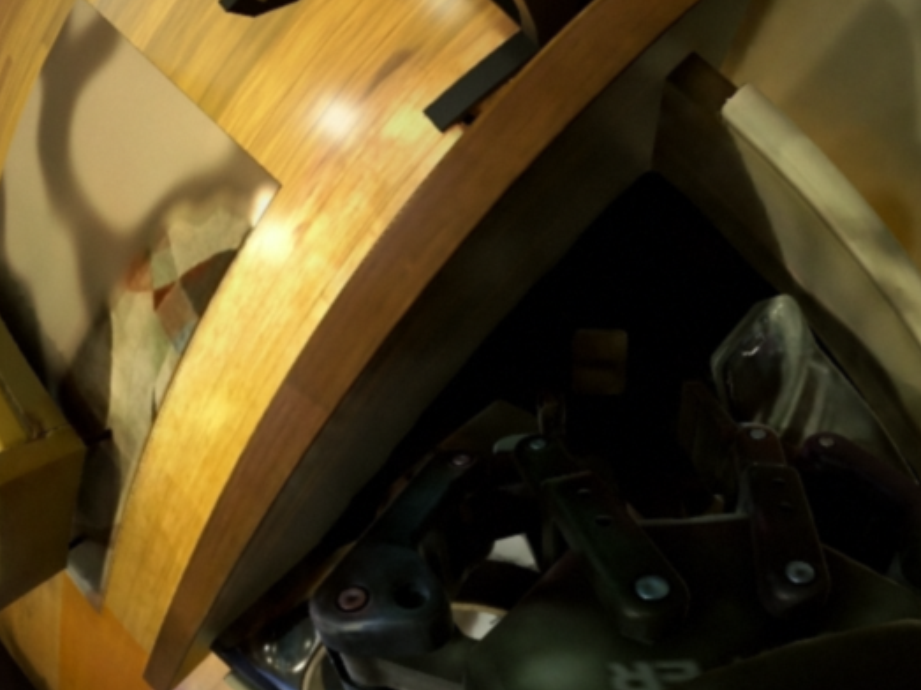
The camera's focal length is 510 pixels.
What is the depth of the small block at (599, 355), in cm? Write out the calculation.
Actual size ≈ 2.6 cm
Opposite edges: (599, 329), (599, 393)
Size in pixels = 393 - 329 = 64 px
Distance from the camera = focal length * actual size / size in pixels = 510 * 2.6 / 64 = 20.7 cm
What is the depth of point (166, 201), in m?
1.115
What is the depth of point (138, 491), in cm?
144.8
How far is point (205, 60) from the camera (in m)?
0.986
